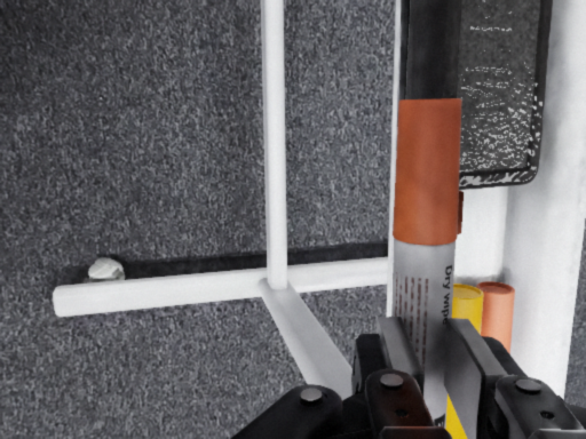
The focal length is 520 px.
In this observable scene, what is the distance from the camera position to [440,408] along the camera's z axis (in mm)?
160

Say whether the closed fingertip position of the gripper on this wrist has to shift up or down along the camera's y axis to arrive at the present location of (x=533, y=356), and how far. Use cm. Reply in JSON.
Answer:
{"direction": "down", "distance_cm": 2.9}

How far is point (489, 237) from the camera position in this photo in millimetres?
260

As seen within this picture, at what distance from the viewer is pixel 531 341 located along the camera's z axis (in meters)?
0.260

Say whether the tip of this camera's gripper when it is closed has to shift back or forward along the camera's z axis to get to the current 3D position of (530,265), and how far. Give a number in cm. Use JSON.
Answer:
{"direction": "forward", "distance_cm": 9.4}

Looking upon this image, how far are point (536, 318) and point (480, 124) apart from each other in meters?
0.108

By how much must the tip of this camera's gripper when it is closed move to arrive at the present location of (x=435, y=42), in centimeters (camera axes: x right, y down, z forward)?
(1.7, -11.0, 4.5)

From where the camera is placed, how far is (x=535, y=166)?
22.2 cm

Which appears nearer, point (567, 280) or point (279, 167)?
point (567, 280)

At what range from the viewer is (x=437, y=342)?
6.09 inches

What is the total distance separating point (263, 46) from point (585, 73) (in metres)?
0.657

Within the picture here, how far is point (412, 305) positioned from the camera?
0.502 ft

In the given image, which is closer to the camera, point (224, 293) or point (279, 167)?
point (279, 167)

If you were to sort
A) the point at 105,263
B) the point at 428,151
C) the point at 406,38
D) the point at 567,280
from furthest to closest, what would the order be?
the point at 105,263 → the point at 567,280 → the point at 406,38 → the point at 428,151

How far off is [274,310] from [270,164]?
236 mm

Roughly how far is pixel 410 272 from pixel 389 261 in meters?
0.096

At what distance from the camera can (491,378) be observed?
0.400 ft

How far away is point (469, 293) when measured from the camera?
0.252 metres

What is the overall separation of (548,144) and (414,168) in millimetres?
127

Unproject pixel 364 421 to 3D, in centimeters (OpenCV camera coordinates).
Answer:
(1.5, 4.3, 11.2)

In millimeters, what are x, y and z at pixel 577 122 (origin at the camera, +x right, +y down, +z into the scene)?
(126, -43, 231)

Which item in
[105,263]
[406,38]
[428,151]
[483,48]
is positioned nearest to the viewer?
[428,151]

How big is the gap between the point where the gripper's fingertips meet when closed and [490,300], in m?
0.105

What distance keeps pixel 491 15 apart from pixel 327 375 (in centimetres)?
49.1

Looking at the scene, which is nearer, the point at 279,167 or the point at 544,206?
the point at 544,206

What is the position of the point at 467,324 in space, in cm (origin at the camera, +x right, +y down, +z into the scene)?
(5.1, 3.1, 15.2)

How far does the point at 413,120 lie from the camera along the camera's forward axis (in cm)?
14.3
